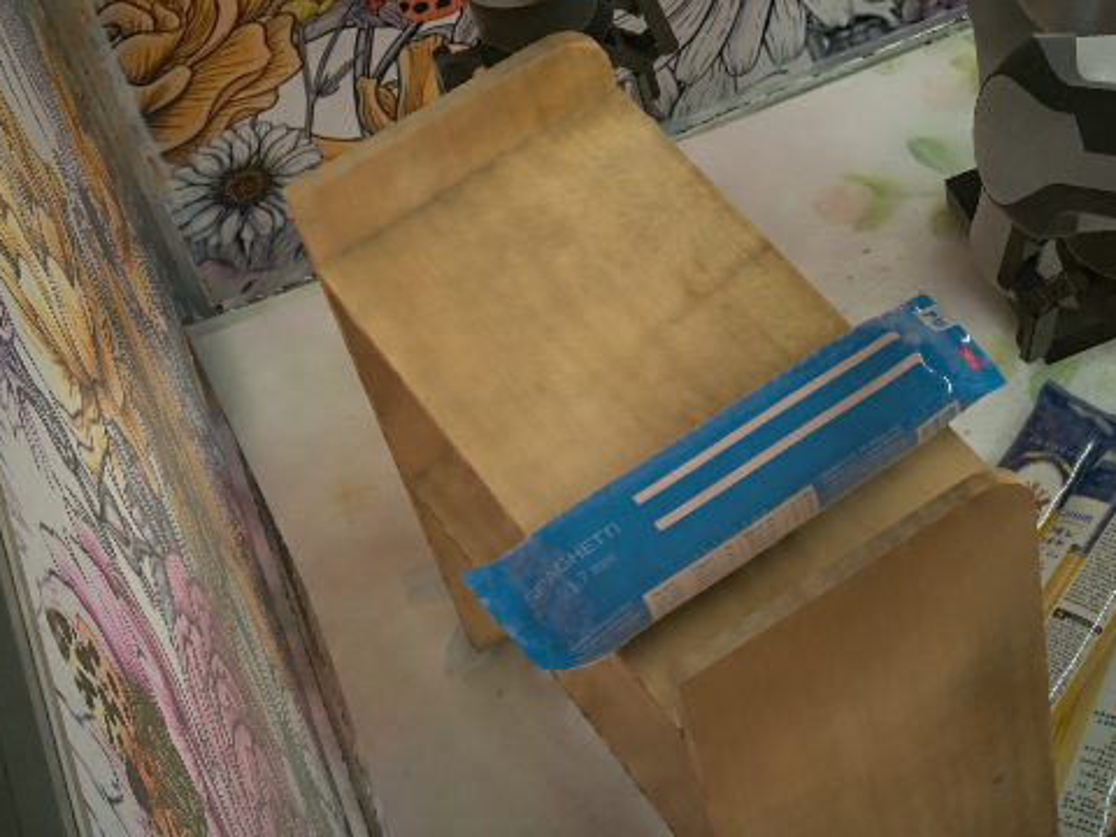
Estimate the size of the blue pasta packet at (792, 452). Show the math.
Physical span ~ 27.8 cm
Opposite edges: (505, 632), (973, 340)
Span in the image = sqrt((973 - 505)**2 + (632 - 340)**2) = 552 px
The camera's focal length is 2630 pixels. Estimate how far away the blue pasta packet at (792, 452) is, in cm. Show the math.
Depth = focal length * physical span / span in the image = 2630 * 27.8 / 552 = 132.5 cm
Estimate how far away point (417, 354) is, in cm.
141.0
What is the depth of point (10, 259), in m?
1.247
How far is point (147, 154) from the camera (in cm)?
196.1
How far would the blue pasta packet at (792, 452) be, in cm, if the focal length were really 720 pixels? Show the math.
Depth = focal length * physical span / span in the image = 720 * 27.8 / 552 = 36.3 cm
